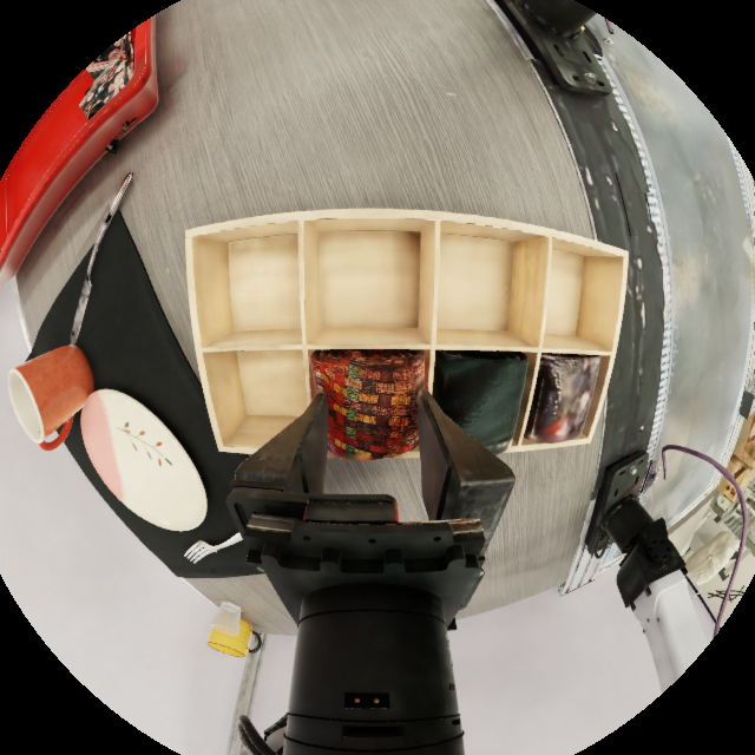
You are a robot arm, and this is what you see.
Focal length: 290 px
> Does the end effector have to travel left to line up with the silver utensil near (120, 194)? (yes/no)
yes
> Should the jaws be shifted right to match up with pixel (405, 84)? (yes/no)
yes
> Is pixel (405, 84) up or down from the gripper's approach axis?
up
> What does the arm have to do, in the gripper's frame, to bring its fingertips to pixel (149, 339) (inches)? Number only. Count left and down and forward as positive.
(8.5, -1.5, 2.6)
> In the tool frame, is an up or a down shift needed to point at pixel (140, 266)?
up
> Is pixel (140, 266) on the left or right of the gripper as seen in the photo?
left
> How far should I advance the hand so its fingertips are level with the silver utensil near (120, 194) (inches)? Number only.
2.6
